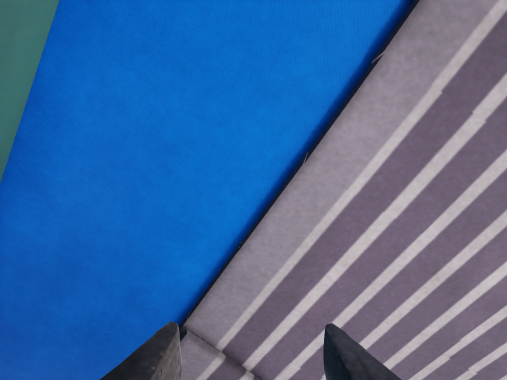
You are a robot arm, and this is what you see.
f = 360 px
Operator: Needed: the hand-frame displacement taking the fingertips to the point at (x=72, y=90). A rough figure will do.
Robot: 3in to the left, 2in up, 4in forward.
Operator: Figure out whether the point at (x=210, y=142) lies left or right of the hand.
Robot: Left.
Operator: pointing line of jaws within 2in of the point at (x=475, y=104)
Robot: No.
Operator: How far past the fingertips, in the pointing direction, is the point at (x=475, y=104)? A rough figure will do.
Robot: 3in.
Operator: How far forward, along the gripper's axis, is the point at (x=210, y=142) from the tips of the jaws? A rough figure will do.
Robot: 4in.
